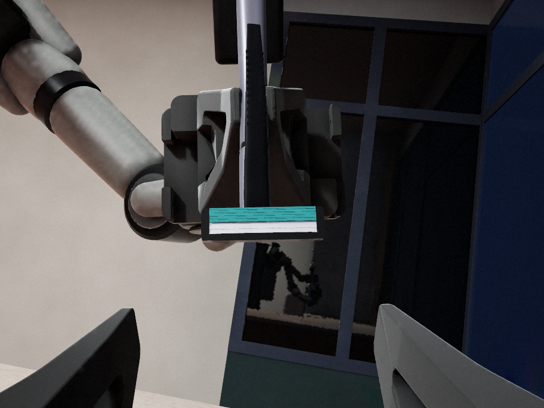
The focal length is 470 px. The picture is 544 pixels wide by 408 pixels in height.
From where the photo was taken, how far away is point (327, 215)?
0.248m

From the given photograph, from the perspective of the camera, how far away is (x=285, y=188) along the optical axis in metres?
0.219

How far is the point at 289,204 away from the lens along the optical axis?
0.760 feet

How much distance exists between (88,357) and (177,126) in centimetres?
18.4

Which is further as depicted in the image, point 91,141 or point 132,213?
point 91,141

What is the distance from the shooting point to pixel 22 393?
0.225ft

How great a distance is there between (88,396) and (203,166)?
0.564 ft

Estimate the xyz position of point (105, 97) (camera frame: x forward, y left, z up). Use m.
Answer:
(0.451, 0.161, 0.103)

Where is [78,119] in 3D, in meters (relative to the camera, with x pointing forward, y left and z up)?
(0.423, 0.175, 0.077)

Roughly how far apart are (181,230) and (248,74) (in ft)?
0.744

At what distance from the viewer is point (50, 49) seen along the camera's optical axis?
46.5cm

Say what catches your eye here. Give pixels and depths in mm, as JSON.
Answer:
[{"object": "razor cartridge", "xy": [247, 227], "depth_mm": 154}]

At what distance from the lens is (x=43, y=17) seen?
46.9cm

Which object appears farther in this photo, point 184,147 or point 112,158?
point 112,158

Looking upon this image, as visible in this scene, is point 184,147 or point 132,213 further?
point 132,213

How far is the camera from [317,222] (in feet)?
0.509

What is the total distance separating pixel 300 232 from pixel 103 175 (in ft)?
1.013

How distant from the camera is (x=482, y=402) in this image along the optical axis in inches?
2.63
